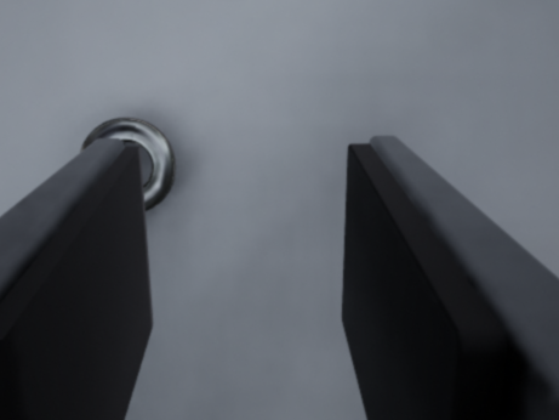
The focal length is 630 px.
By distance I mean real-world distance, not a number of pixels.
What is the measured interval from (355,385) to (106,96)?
8.3 cm

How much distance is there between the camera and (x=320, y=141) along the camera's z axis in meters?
0.133

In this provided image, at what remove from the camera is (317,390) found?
141 mm

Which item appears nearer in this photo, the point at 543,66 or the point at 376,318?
the point at 376,318

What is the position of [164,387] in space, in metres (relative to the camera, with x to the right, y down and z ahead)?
(-0.026, 0.039, 0.139)

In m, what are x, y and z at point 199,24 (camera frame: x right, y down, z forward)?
(-0.017, -0.038, 0.129)

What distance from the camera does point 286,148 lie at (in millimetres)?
133

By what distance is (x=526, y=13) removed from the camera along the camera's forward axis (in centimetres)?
13.1

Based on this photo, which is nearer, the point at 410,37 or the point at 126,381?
the point at 126,381

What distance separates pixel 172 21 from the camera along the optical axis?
129 millimetres

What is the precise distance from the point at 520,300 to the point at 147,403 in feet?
0.372

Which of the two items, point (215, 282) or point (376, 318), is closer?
point (376, 318)

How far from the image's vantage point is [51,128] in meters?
0.131

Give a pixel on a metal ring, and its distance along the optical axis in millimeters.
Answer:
(160, 185), 126 millimeters

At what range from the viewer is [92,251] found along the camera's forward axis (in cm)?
6.1

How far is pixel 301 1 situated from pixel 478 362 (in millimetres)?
103

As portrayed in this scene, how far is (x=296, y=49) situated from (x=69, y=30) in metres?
0.047

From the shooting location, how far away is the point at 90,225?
0.198 feet
